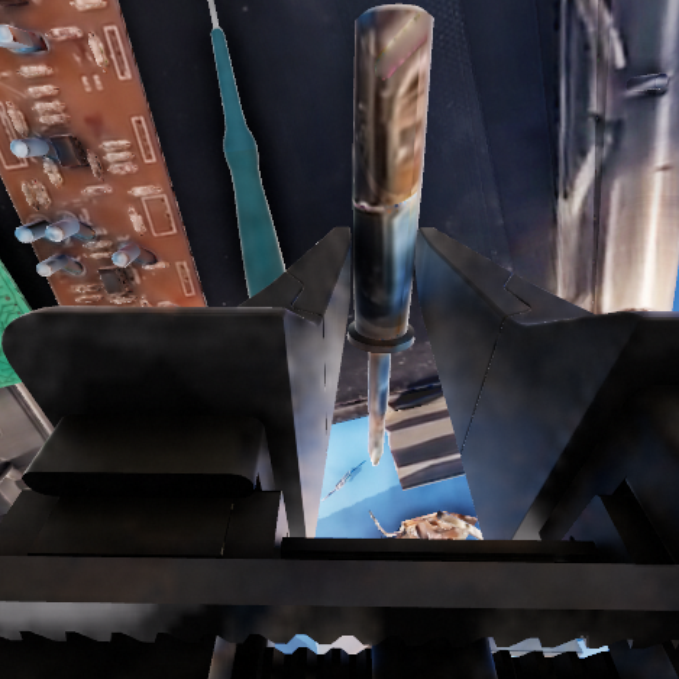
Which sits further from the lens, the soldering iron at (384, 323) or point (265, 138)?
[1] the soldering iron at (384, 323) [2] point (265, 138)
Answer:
[2]
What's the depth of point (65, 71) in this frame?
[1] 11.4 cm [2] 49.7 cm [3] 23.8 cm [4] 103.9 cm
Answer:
[1]
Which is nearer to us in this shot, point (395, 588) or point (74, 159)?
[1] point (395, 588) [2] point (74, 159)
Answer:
[1]
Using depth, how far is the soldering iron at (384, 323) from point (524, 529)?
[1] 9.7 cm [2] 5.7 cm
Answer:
[2]
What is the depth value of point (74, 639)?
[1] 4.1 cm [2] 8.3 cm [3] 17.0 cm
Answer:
[1]
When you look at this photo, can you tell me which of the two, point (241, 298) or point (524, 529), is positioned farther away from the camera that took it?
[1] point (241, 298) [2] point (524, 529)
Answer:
[1]
